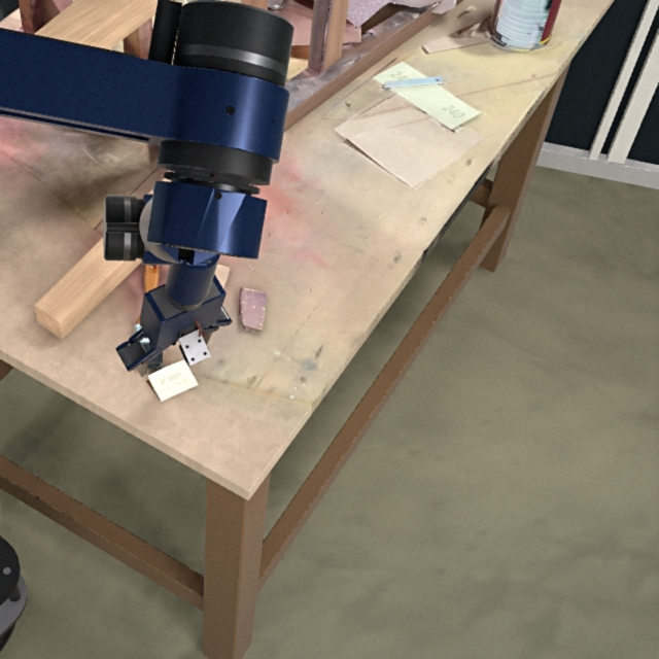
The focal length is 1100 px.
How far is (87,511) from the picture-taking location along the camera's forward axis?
200.1cm

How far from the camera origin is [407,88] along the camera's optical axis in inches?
72.52

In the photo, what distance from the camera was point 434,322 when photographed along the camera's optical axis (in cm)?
235.7

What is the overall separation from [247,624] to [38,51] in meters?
1.50

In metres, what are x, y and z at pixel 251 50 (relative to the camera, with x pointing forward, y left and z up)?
(0.679, 0.048, 0.173)

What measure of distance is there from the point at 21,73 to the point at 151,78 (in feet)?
0.26

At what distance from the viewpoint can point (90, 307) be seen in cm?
148.1

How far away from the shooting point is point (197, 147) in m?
0.68

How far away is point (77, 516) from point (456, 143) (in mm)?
948

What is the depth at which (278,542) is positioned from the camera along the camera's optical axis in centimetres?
200.1

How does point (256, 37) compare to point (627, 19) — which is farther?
point (627, 19)

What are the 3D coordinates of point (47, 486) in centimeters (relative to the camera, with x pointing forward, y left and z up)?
(202.4, 52.0, -29.0)

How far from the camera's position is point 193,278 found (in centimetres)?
111.3

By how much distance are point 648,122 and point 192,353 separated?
2.00 meters

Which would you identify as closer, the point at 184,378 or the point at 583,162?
the point at 184,378

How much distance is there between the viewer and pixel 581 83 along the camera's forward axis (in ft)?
9.31

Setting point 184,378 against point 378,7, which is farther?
point 378,7

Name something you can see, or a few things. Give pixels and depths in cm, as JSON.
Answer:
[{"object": "flat beige sandpaper sheet", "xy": [383, 136], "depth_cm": 176.3}, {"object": "small sandpaper strip", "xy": [449, 111], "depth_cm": 181.2}]
